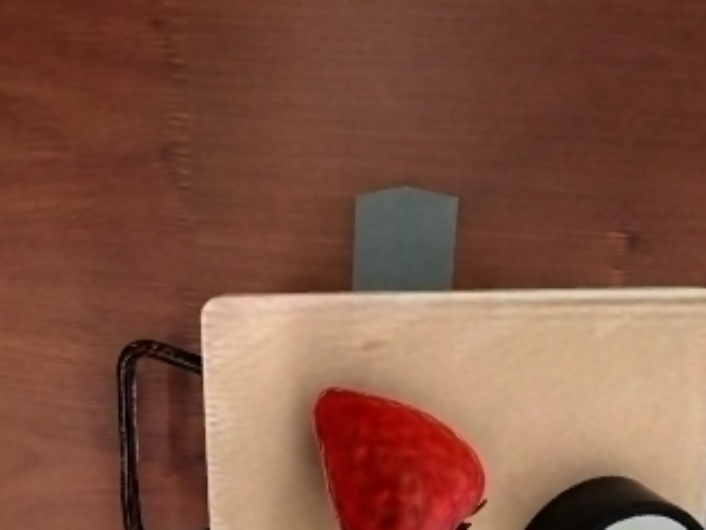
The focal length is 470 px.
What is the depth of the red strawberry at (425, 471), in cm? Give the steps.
Physical size ≈ 3.8 cm
Endpoints: (328, 493), (479, 459)
Size in pixels = √((479 − 328)² + (493 − 459)²) = 155 px
Distance = focal length × physical size ÷ size in pixels = 470 × 3.8 ÷ 155 = 11.5 cm
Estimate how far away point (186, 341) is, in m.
0.25
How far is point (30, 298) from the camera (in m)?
0.25
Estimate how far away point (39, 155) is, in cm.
23.7
